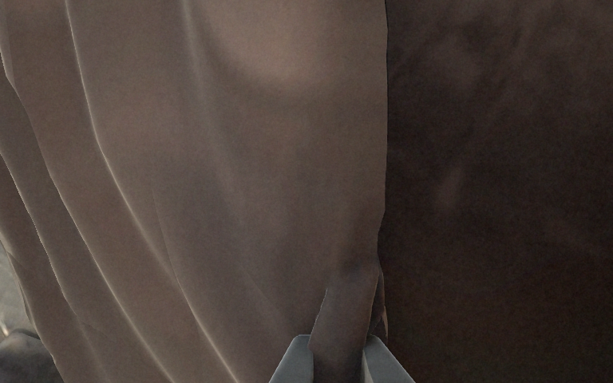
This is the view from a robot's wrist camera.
Question: Check whether the point at [381, 235] lies at a greater depth than the point at [227, 356]. Return a boolean.
Answer: true

Question: Which of these two is further from the camera: the point at [543, 327], the point at [82, 353]?
Answer: The point at [82, 353] is further.

Question: When you look at this photo, can you tell me which of the two, the point at [377, 294] or the point at [196, 222], is positioned farther away from the camera that took it?
Answer: The point at [196, 222] lies farther out.

Question: How far from the point at [377, 294] is the point at [82, 353]?
Answer: ~20.5 cm

Question: What's the z-distance of the point at [227, 319] from the camera?
Answer: Its depth is about 16.2 cm.

